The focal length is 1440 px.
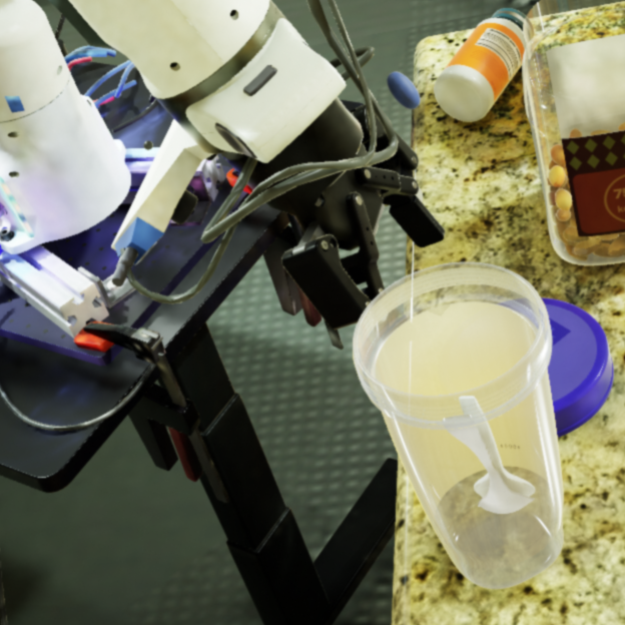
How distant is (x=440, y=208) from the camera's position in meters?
1.12

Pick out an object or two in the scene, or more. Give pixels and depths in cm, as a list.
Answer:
- transparent container (495, 479): 76.2 cm

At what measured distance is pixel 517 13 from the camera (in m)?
1.22

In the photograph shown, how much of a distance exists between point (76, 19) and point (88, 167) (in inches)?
25.37

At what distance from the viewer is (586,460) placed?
90.3 cm

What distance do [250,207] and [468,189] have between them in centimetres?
39.7

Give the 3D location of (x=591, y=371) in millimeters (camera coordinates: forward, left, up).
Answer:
(924, -178, -37)

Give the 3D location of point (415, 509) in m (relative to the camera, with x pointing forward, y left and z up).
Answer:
(0.909, -0.065, -0.124)

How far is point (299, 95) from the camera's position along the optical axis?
77.2 centimetres

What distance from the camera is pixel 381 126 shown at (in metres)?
0.93

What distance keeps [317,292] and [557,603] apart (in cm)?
22.7

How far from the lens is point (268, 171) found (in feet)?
2.77

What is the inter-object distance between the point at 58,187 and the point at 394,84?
67.5 cm

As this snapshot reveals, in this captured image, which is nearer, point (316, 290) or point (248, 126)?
point (248, 126)

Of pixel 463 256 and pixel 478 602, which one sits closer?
pixel 478 602

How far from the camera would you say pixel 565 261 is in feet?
3.42

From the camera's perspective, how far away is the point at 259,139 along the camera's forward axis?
0.77m

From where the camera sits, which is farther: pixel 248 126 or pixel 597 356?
pixel 597 356
